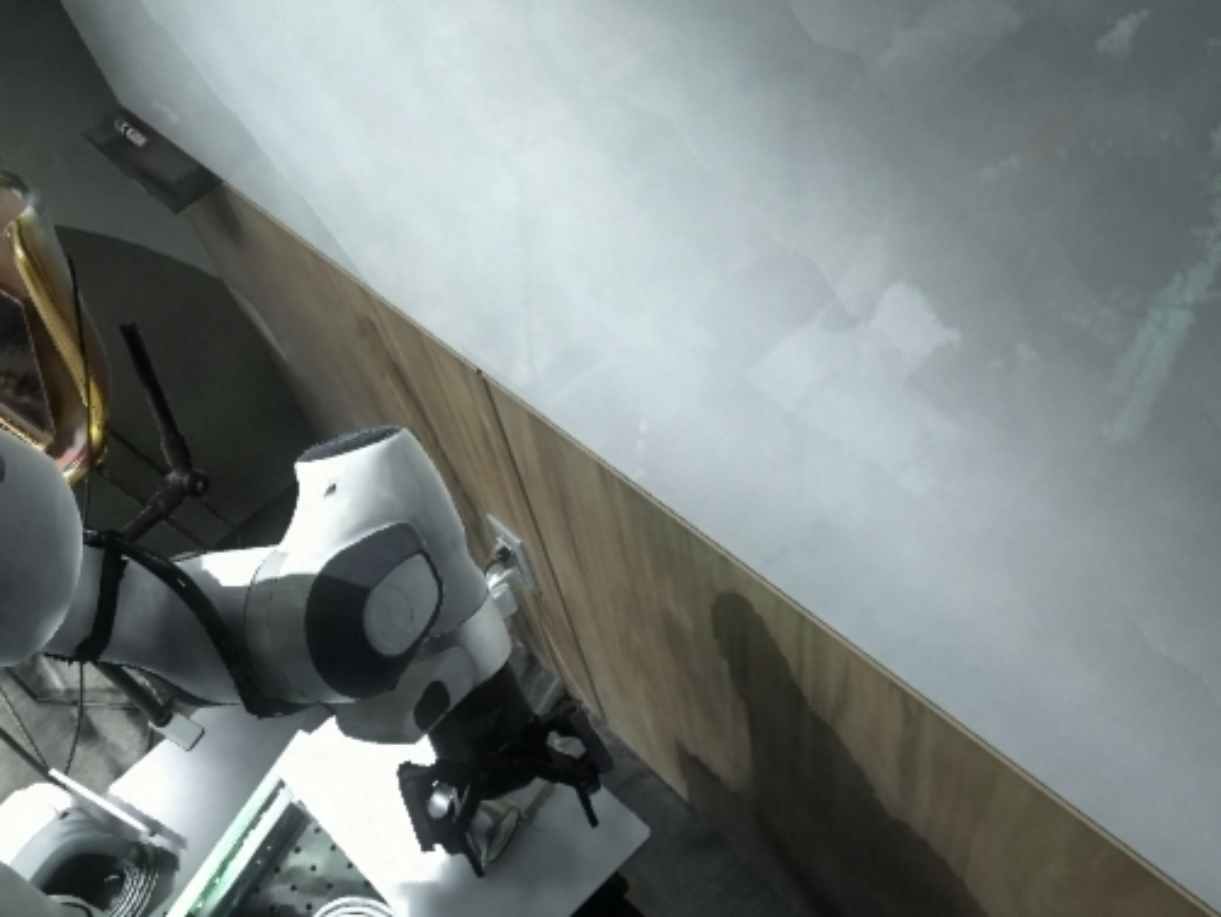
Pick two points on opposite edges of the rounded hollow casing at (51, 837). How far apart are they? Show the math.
Physical size ≈ 11.9 cm
Opposite edges: (5, 801), (104, 878)
Apparent size = √((104 - 5)² + (878 - 801)²) = 125 px
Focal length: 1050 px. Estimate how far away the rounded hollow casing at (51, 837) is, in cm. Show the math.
Distance from the camera = focal length × physical size / apparent size = 1050 × 11.9 / 125 = 100.0 cm
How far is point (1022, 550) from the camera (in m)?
0.575
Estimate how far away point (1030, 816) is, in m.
0.776
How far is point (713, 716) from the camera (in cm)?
125.9
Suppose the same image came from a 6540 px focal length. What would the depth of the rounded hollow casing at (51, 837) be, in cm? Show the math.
Distance from the camera = focal length × physical size / apparent size = 6540 × 11.9 / 125 = 622.6 cm
